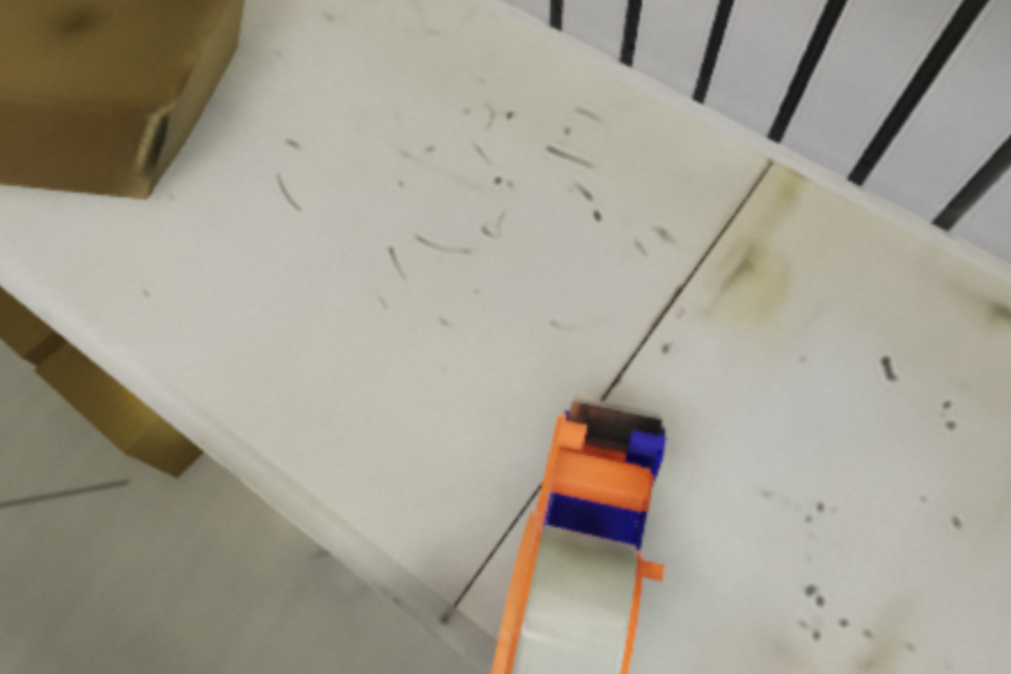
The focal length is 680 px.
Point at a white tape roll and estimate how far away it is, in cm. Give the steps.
Position in the image: (562, 599)
Opposite edges: (525, 611), (627, 634)
Span in pixels = √((627 − 525)² + (634 − 611)²) = 105 px
True span ≈ 4.4 cm
Distance from the camera = focal length × true span / span in pixels = 680 × 4.4 / 105 = 28.5 cm
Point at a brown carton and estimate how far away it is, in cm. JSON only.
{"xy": [108, 26], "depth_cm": 48.8}
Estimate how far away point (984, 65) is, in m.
0.41
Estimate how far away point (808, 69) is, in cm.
49.1
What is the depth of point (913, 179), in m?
0.50
